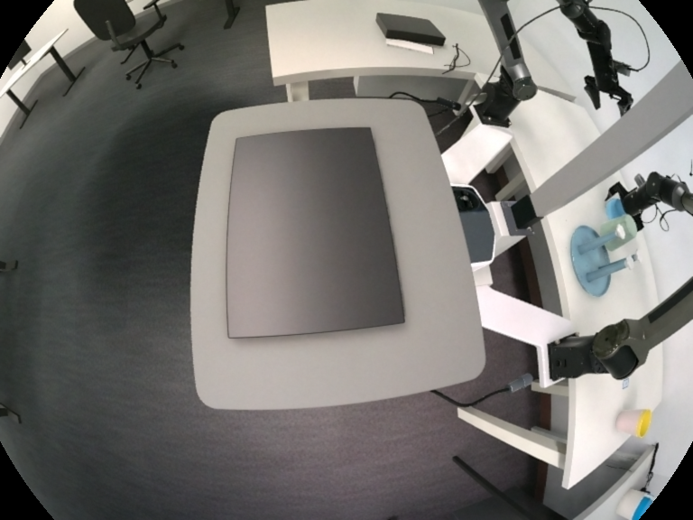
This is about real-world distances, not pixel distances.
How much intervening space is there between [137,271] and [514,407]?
6.861ft

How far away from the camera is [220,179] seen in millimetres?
393

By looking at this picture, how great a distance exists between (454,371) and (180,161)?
1.668 m

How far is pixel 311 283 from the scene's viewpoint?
0.339 m

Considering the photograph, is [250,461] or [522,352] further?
[522,352]

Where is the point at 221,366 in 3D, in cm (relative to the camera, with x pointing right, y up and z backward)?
(-16.9, -14.4, -31.7)

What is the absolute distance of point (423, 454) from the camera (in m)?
0.982

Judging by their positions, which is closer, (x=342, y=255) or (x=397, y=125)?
(x=342, y=255)

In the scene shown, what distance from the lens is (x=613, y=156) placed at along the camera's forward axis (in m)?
0.215

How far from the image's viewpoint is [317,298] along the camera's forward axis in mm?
334

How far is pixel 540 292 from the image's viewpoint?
1146mm

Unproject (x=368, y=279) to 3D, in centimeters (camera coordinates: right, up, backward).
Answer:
(2.8, -2.5, -34.5)

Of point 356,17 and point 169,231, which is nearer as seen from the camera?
point 356,17

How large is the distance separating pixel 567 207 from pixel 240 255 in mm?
723

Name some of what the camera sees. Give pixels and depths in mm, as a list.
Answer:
- blue cup stand (596, 271): 422 mm
- dark grey slab (322, 230): 359 mm
- flat black box (393, 23): 620 mm

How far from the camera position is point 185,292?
1117 millimetres

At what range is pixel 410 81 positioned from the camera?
55.35 inches

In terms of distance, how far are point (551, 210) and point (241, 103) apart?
1.768 meters
